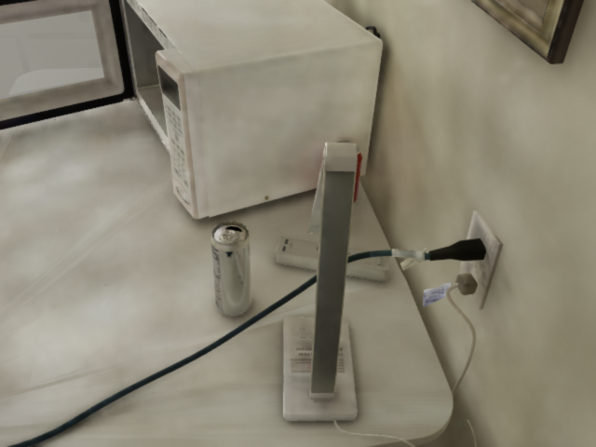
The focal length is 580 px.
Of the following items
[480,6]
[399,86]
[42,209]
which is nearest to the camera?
[480,6]

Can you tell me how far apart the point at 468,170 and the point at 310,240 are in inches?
14.71

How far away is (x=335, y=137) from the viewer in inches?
44.28

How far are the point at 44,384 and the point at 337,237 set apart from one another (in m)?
0.481

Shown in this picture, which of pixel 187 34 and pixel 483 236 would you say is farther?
pixel 187 34

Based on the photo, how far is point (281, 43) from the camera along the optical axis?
1013 millimetres

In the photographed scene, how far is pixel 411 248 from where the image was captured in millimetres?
1035

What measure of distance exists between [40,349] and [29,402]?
0.091 meters

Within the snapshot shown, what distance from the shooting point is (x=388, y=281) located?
3.293 ft

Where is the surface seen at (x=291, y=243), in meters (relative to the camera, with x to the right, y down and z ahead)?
(-0.012, 0.036, 1.027)

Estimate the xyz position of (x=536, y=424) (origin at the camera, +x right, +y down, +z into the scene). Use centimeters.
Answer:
(28.7, 24.1, 68.4)

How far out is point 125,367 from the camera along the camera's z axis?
0.849 m

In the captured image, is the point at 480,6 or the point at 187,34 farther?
the point at 187,34

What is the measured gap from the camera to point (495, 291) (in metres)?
0.750

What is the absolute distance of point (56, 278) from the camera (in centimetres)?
98.1

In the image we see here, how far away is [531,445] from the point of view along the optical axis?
70.1cm

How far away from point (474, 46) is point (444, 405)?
49.6 cm
